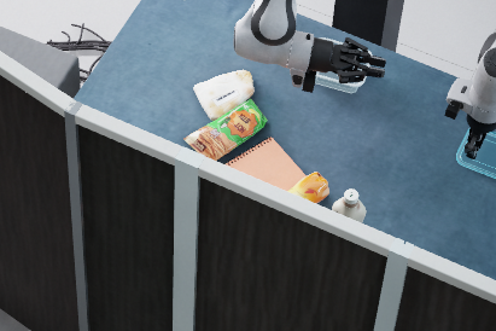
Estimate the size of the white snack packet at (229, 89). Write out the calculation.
Actual size: about 14.0 cm
Opposite edges: (201, 104), (252, 79)
Size in the image = sqrt((252 - 201)^2 + (104 - 79)^2) = 57 px
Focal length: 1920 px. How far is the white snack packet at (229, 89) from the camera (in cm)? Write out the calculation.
Depth = focal length * actual size / size in the image = 1920 * 14.0 / 57 = 471.6 cm
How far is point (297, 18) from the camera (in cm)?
466.0
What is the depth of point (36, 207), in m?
4.400
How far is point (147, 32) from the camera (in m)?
4.616
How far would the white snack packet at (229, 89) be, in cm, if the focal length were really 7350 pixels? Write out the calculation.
Depth = focal length * actual size / size in the image = 7350 * 14.0 / 57 = 1805.3 cm
